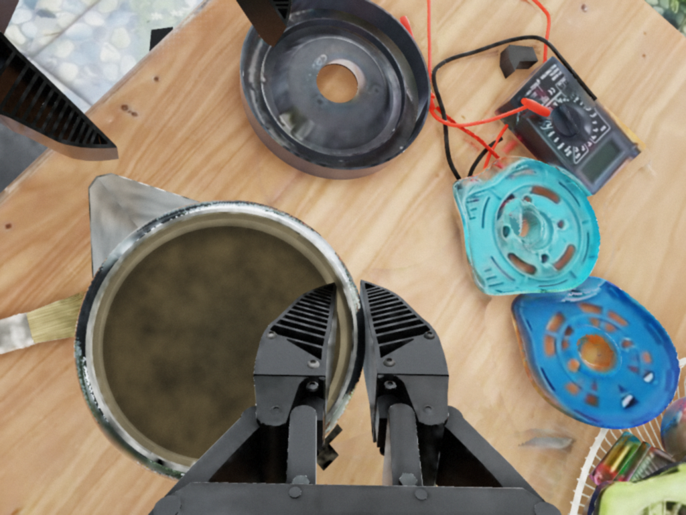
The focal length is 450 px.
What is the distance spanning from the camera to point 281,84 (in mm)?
361

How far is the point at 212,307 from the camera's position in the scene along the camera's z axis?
1.011ft

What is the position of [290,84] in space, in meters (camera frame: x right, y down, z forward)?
(-0.042, -0.136, 0.358)

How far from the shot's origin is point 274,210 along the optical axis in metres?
0.171

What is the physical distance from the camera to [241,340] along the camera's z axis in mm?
310

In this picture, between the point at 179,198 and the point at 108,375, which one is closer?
the point at 179,198

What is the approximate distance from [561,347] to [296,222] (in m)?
0.295

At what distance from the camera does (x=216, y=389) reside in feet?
0.982

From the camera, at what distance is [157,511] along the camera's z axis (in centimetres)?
8.3

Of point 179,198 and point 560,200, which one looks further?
point 560,200

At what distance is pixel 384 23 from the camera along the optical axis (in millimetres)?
389

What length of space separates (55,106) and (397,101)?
0.277 metres

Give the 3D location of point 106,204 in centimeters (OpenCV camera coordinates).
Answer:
(-9.9, -2.2, 18.9)

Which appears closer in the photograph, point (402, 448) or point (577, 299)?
point (402, 448)

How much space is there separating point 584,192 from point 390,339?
0.331m

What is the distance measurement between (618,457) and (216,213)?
0.369 m

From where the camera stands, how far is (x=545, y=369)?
364 mm
